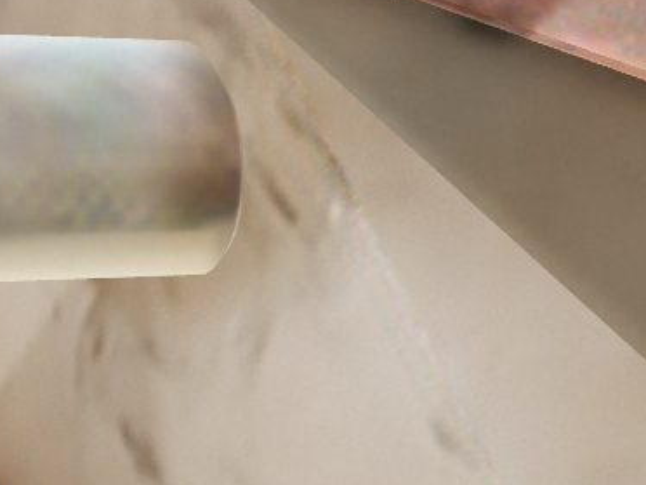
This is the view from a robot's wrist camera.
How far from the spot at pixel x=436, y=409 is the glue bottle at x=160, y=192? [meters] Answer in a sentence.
Between the glue bottle at x=160, y=192 and the spot at pixel x=436, y=409, the distance is 0.119 m.

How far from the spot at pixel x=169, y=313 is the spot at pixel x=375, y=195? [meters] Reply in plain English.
Straight-line distance, the spot at pixel x=375, y=195 to the spot at pixel x=169, y=313: 0.062 m.

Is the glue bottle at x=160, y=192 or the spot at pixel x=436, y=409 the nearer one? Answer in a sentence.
Comparing the glue bottle at x=160, y=192 with the spot at pixel x=436, y=409, the nearer to the camera is the glue bottle at x=160, y=192.

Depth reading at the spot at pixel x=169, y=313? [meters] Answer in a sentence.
In this image, the depth of the spot at pixel x=169, y=313 is roughly 0.359 m.

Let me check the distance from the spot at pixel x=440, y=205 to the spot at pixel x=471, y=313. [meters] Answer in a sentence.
The distance from the spot at pixel x=440, y=205 to the spot at pixel x=471, y=313 is 0.024 m.

